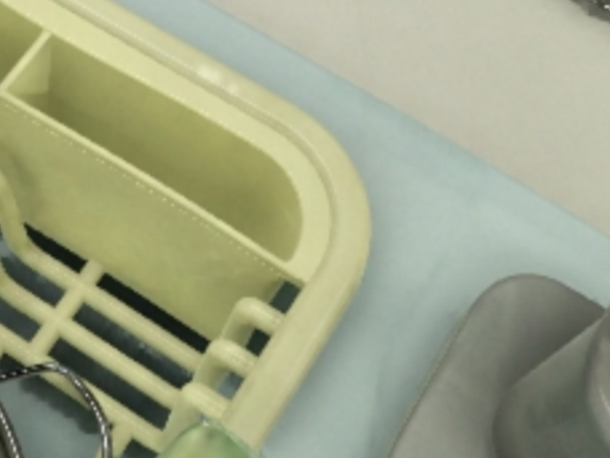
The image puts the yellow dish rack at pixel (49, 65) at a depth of 24.2 cm.
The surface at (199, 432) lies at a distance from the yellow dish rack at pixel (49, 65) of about 13.7 cm.
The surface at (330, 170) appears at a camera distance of 23.0 cm.
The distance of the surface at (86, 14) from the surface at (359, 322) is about 7.5 cm.
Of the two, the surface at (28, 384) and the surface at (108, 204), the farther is the surface at (28, 384).
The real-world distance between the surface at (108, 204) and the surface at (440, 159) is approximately 6.3 cm.
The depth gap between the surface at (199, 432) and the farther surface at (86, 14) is 11.4 cm.
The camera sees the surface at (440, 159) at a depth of 24.5 cm.
